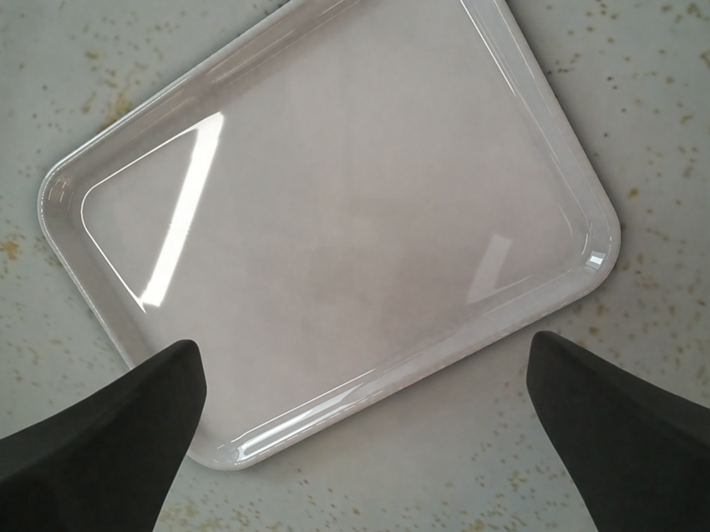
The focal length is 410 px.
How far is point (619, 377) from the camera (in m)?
0.091
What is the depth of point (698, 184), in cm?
20.4
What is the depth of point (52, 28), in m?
0.221
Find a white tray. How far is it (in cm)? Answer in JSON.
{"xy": [288, 153], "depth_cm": 21.6}
